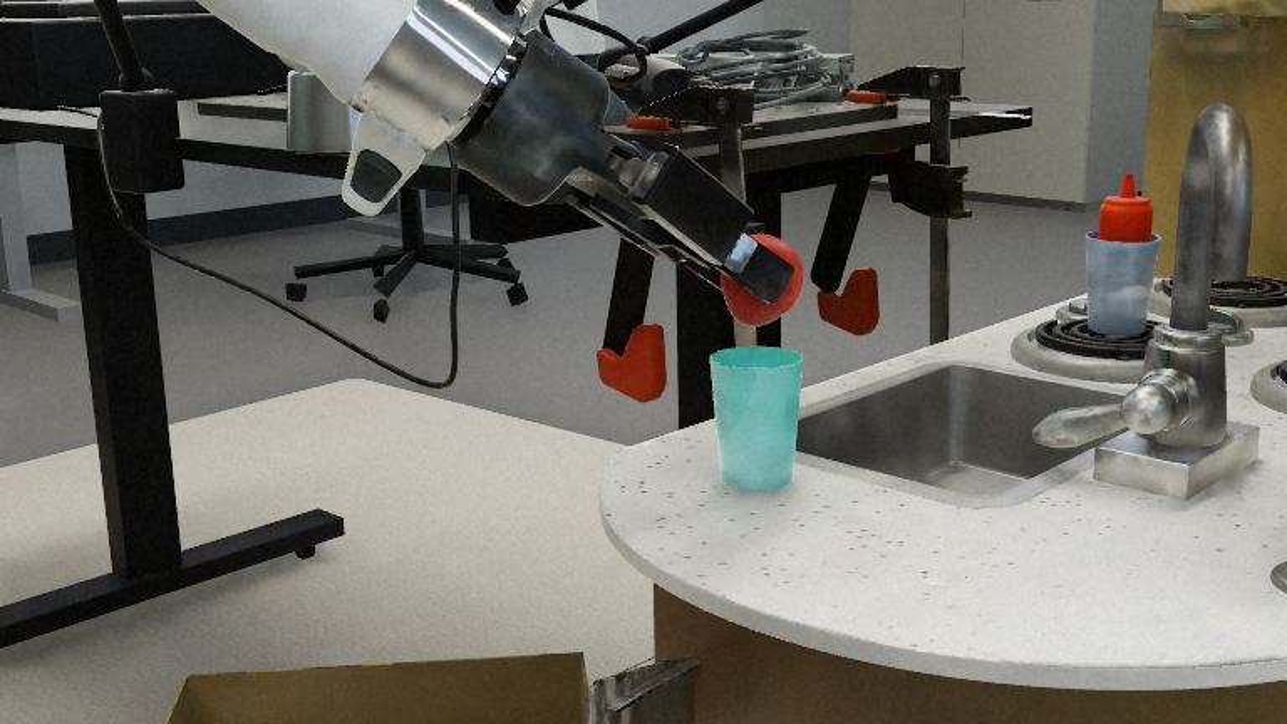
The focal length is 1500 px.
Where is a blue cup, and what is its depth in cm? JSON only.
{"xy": [1133, 267], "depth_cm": 99.0}
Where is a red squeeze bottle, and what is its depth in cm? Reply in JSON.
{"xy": [1125, 218], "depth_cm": 98.8}
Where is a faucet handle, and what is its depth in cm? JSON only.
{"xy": [1145, 403], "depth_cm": 74.2}
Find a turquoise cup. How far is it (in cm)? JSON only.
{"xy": [758, 463], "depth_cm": 76.4}
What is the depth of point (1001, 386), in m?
0.99
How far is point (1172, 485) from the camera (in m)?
0.75
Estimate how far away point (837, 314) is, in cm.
130.5
